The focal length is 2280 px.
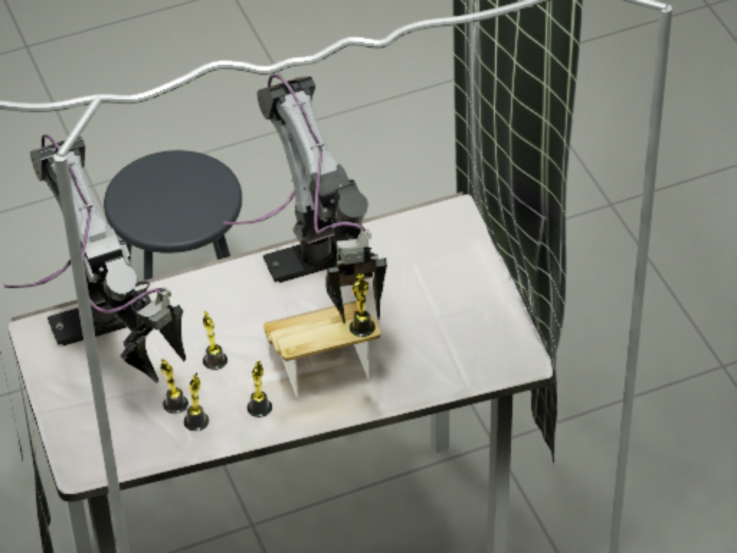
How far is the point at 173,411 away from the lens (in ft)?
14.59

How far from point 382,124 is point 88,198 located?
5.973 feet

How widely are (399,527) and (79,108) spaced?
165.3cm

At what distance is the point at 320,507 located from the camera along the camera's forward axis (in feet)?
17.09

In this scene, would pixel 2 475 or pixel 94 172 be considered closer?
pixel 2 475

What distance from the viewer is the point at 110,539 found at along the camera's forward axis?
4527 millimetres

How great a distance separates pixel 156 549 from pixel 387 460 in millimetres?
579

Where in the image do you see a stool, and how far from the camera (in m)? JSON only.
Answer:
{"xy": [200, 189], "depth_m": 5.273}

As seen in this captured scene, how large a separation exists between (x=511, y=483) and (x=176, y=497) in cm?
77.1

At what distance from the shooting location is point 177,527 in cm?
517.9

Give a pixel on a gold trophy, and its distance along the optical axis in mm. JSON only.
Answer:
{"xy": [174, 396], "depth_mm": 4431}

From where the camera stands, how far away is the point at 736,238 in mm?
5771

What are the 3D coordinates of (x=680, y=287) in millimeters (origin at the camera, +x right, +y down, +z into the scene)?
(772, 27, 5659)

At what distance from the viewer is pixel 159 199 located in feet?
17.23

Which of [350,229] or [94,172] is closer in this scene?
[350,229]

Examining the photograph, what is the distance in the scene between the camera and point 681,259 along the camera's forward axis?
225.32 inches

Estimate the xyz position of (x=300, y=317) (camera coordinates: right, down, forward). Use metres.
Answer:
(-0.136, 0.081, 4.533)

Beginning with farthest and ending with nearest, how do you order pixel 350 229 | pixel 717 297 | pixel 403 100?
pixel 403 100, pixel 717 297, pixel 350 229

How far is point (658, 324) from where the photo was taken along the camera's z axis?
5575mm
